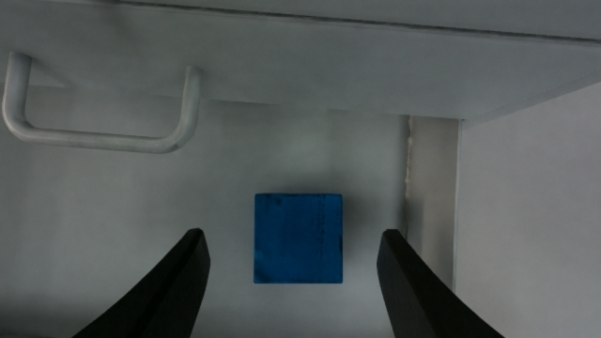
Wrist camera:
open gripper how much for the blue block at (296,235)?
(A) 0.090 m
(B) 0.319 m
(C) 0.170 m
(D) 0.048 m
(D)

